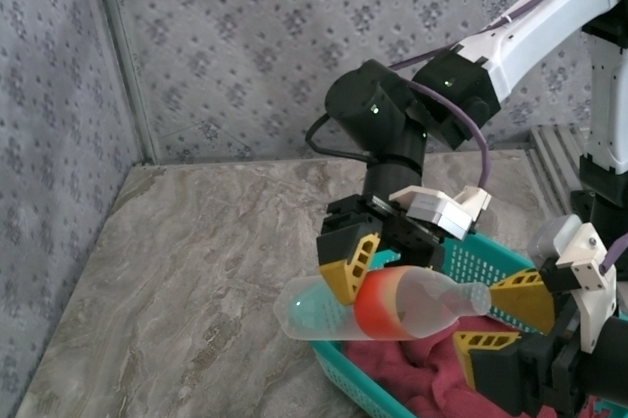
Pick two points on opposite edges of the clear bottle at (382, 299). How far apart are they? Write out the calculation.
True size ≈ 6.0 cm
Edge pixels: (382, 268), (382, 340)
Size in the image = 340 - 268 = 72 px
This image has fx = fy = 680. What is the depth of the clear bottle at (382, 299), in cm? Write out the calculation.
Distance = focal length · true size / size in the image = 680 · 6.0 / 72 = 56.7 cm
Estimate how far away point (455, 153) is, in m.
1.210
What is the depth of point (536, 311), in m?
0.531
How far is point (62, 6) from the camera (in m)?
0.986
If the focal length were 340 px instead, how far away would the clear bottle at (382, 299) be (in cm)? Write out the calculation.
Distance = focal length · true size / size in the image = 340 · 6.0 / 72 = 28.3 cm
